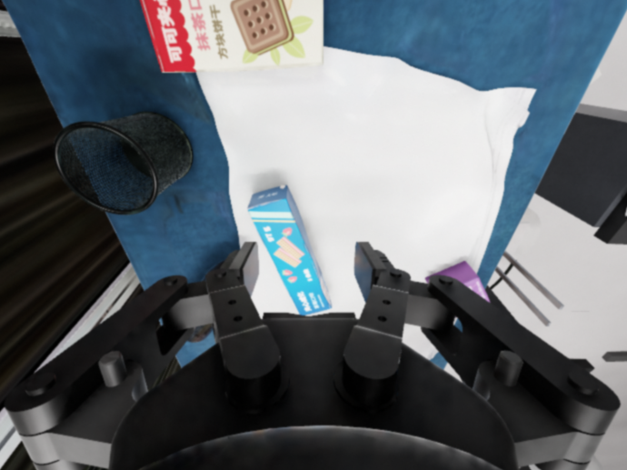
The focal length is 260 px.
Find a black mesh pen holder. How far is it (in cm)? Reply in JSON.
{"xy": [134, 145], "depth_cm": 23.0}
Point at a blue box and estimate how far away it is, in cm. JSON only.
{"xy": [301, 275], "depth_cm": 37.8}
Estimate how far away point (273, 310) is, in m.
0.483
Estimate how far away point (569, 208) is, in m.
0.433
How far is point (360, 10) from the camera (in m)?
0.255
